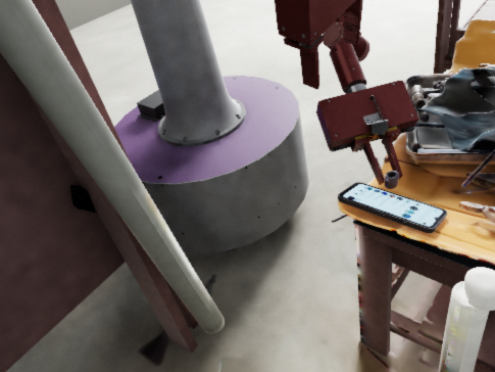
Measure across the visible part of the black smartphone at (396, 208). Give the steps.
Actual size ~ 15.8 cm
Edge pixels: (344, 190), (440, 223)
Size in pixels = sqrt((440 - 344)**2 + (223 - 190)**2) = 102 px
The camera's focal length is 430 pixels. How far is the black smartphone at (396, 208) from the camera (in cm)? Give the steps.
Depth = focal length * actual size / size in pixels = 430 * 15.8 / 102 = 66.6 cm
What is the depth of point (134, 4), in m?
0.974
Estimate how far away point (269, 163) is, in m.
1.074
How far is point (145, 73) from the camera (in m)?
2.391
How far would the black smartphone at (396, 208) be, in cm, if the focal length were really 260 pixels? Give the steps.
Depth = focal length * actual size / size in pixels = 260 * 15.8 / 102 = 40.3 cm
